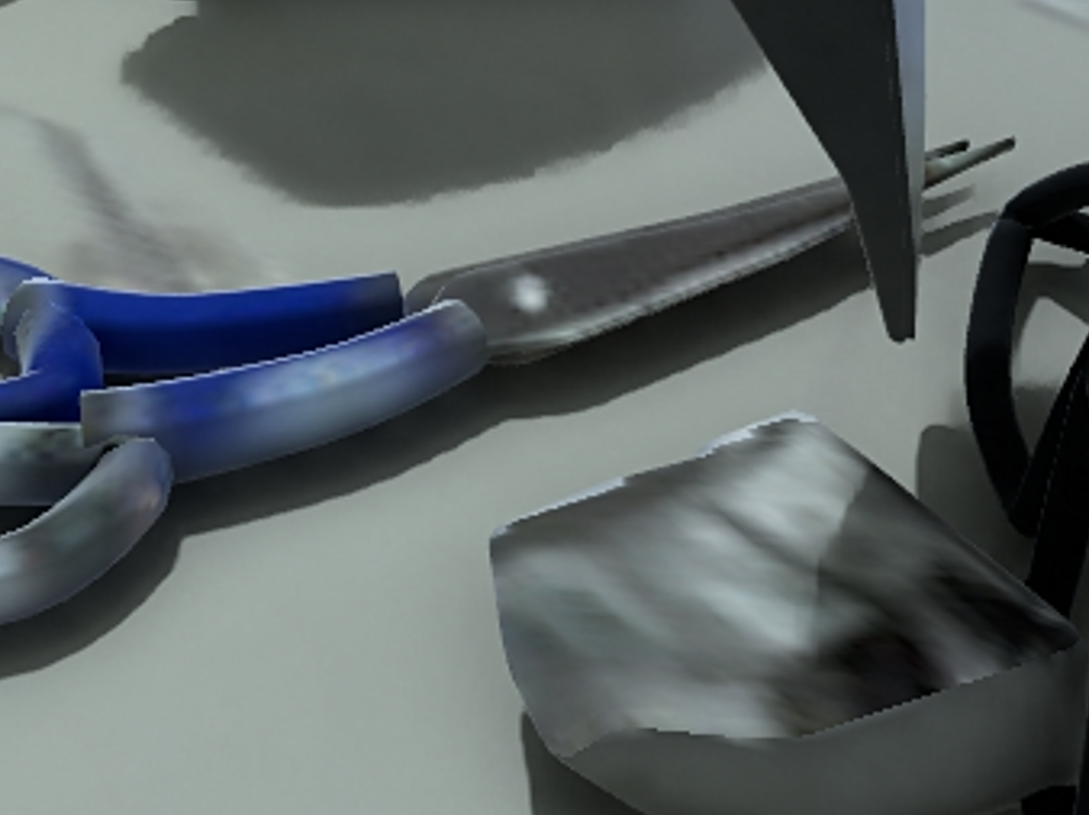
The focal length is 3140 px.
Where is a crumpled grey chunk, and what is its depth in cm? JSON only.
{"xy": [884, 681], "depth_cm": 30.0}
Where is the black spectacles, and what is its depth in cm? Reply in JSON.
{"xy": [1084, 442], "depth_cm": 33.8}
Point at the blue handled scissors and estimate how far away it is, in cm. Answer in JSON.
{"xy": [240, 417], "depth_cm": 35.4}
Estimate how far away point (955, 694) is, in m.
0.301
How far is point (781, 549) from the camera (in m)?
0.318
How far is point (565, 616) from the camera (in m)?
0.308
